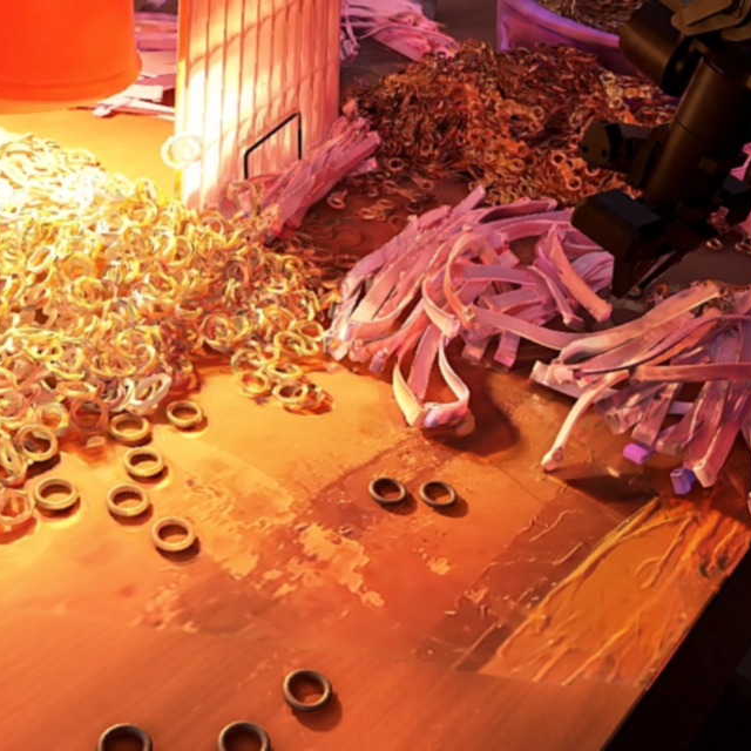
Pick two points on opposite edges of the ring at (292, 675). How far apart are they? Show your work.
True size: about 2.8 cm
Edges: (282, 691), (331, 691)
Size in pixels = 331 - 282 = 49 px
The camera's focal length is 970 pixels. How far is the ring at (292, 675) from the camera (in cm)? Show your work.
Depth = focal length * true size / size in pixels = 970 * 2.8 / 49 = 55.4 cm
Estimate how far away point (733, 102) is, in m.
0.688
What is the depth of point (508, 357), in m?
0.878
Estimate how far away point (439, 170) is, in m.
1.212
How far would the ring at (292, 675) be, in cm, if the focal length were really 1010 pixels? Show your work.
Depth = focal length * true size / size in pixels = 1010 * 2.8 / 49 = 57.7 cm
